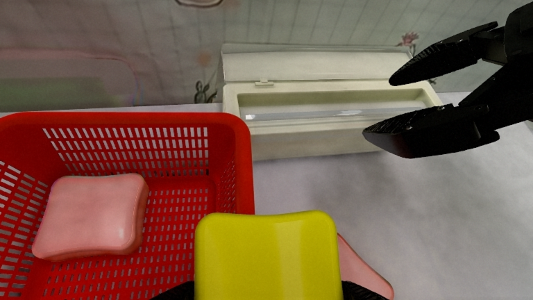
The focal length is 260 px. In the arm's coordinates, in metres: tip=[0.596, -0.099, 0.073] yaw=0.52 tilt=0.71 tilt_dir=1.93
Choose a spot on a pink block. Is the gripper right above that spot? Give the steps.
Pink block: at (78, 205)
Where the gripper would land: (251, 285)
Offset right in the image ≈ -0.194 m
Offset up in the image ≈ 0.072 m
Image right, in the arm's axes = (cos(yaw), sin(yaw)) = (cos(0.52), sin(0.52)) = (0.868, 0.497)
Image up, in the arm's axes = (-sin(yaw), cos(yaw)) = (-0.497, 0.868)
Move = offset right · image right + offset up · image up = -0.194 · (0.868, 0.497) + 0.072 · (-0.497, 0.868) = (-0.204, -0.034) m
Target = tip + move = (0.596, -0.099) + (-0.204, -0.034) = (0.392, -0.133) m
Distance to move = √((-0.204)² + (-0.034)²) = 0.207 m
Lined up (within 0.02 m)? 0.207 ≥ 0.02, so no
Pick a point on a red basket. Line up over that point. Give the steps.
Red basket: at (23, 154)
Where the gripper would land: (251, 285)
Offset right in the image ≈ -0.245 m
Offset up in the image ≈ 0.112 m
Image right, in the arm's axes = (cos(yaw), sin(yaw)) = (cos(0.52), sin(0.52)) = (0.868, 0.497)
Image up, in the arm's axes = (-sin(yaw), cos(yaw)) = (-0.497, 0.868)
Move = offset right · image right + offset up · image up = -0.245 · (0.868, 0.497) + 0.112 · (-0.497, 0.868) = (-0.268, -0.025) m
Target = tip + move = (0.596, -0.099) + (-0.268, -0.025) = (0.328, -0.124) m
Distance to move = √((-0.268)² + (-0.025)²) = 0.269 m
Lined up before the move (within 0.02 m)? 0.269 ≥ 0.02, so no
